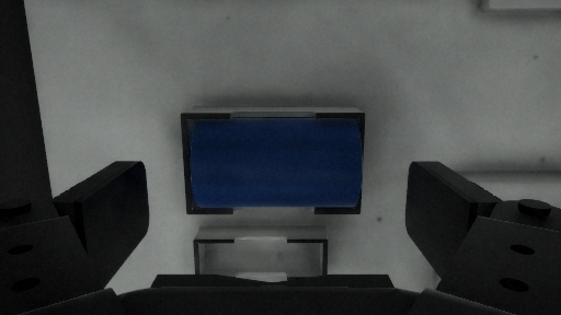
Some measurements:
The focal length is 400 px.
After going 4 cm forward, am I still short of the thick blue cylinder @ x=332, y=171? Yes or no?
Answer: No.
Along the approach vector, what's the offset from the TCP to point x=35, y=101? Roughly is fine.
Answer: 6 cm.
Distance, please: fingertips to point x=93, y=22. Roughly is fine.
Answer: 10 cm.
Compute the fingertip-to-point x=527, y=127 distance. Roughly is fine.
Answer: 11 cm.
